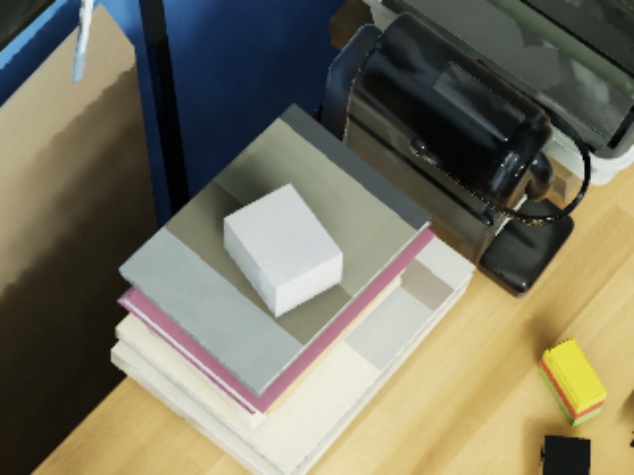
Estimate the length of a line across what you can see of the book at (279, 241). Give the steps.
True span: about 23.8 cm
Opposite edges: (187, 334), (362, 159)
Span in the image = sqrt((362 - 187)^2 + (334 - 159)^2) = 247 px
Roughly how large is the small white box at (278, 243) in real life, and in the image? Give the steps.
True span: about 10.4 cm
Opposite edges: (249, 204), (316, 294)
Span in the image = sqrt((316 - 249)^2 + (294 - 204)^2) = 112 px
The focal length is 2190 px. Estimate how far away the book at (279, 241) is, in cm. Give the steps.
Depth = focal length * true span / span in the image = 2190 * 23.8 / 247 = 211.0 cm
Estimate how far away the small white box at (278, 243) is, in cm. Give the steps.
Depth = focal length * true span / span in the image = 2190 * 10.4 / 112 = 203.4 cm
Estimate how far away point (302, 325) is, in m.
1.984
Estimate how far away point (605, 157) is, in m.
2.198
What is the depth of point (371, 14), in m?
2.271
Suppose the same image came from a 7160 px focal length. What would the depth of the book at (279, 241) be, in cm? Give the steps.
Depth = focal length * true span / span in the image = 7160 * 23.8 / 247 = 689.9 cm
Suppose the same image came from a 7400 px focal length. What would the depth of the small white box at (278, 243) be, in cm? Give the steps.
Depth = focal length * true span / span in the image = 7400 * 10.4 / 112 = 687.1 cm
